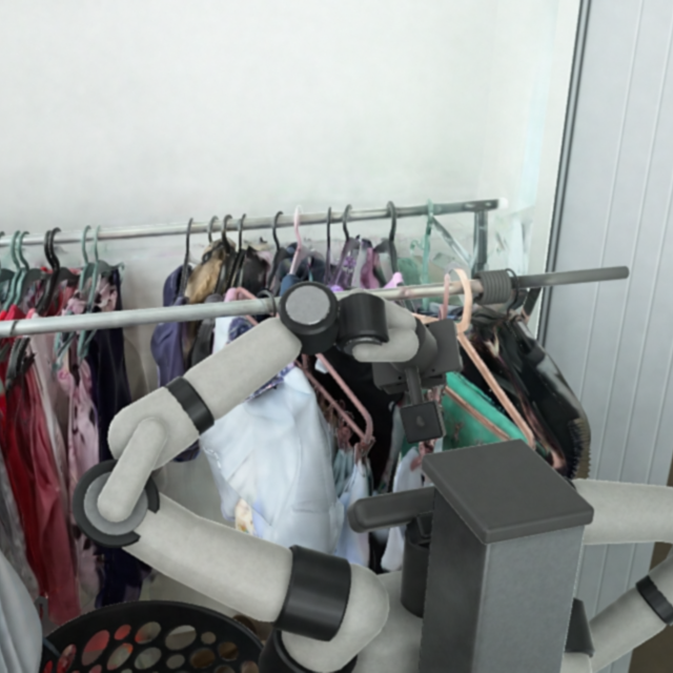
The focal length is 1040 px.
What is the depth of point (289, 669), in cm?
109.3
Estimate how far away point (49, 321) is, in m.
1.503
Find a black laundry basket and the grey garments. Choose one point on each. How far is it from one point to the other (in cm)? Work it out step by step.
Black laundry basket: pixel (78, 633), depth ≈ 177.1 cm
Grey garments: pixel (1, 630), depth ≈ 148.0 cm
Difference in the image plane ≈ 11.2 cm
Depth difference = 177.1 − 148.0 = 29.1 cm
Straight-line distance = √(difference in the image plane² + depth difference²) = √(11.2² + 29.1²) = 31.2 cm
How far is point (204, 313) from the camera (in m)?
1.530
